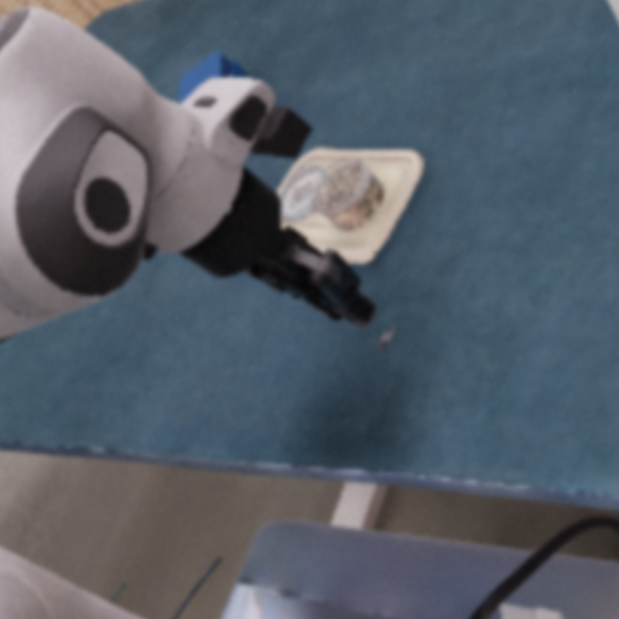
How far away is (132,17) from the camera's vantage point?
5.407ft

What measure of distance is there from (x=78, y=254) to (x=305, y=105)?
2.042 feet

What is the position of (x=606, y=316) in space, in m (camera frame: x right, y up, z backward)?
(0.212, -0.005, -0.789)

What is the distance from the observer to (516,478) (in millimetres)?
765

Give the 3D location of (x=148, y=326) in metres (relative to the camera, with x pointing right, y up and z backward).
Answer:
(-0.162, -0.017, -1.164)

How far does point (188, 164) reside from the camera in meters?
0.718

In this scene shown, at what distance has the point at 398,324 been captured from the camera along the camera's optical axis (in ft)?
3.035

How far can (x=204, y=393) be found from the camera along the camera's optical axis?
104.3cm

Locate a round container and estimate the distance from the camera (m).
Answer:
(353,209), 1.000 m

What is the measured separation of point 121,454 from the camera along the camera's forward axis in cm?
108.9

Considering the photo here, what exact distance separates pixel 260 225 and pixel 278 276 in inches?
2.08

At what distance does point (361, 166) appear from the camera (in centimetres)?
102.1

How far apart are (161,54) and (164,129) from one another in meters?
0.839

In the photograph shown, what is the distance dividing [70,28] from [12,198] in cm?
12.2

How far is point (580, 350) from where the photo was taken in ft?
2.584
